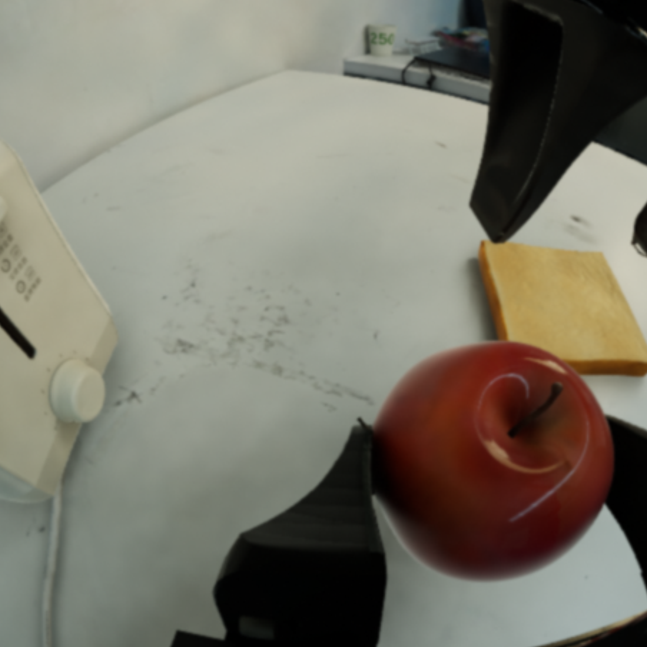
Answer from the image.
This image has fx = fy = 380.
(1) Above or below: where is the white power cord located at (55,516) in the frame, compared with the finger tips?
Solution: Below.
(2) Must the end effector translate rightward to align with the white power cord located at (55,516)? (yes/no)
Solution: No.
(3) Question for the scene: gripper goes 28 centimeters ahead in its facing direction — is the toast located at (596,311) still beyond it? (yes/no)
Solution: No.
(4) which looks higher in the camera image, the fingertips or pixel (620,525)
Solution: The fingertips.
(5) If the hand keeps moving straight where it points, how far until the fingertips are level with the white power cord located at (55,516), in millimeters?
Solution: Approximately 12 millimeters.
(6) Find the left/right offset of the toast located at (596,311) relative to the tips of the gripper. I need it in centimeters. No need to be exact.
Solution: 12 centimeters right.
